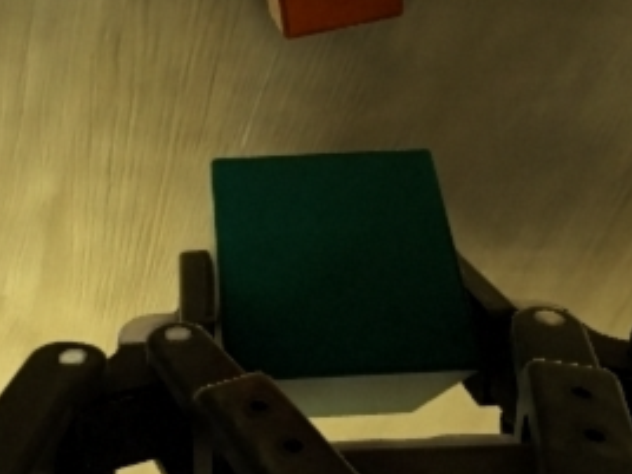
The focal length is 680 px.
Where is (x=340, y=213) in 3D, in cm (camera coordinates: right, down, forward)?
(0.4, -0.6, 15.0)

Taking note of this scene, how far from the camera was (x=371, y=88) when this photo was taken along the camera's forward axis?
0.277 metres

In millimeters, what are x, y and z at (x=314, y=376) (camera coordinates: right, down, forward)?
(-2, 26, 135)

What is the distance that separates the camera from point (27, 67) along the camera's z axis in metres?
0.243

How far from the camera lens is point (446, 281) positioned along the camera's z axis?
0.483 feet

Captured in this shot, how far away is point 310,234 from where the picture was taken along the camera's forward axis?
14.7 cm

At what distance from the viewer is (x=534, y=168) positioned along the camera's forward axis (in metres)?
0.311

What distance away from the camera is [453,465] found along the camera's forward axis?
100 millimetres

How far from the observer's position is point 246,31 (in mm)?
254

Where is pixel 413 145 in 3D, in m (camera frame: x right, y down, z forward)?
(0.038, -0.039, 0.294)

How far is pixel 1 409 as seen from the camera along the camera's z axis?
0.098 metres

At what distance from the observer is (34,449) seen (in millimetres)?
91
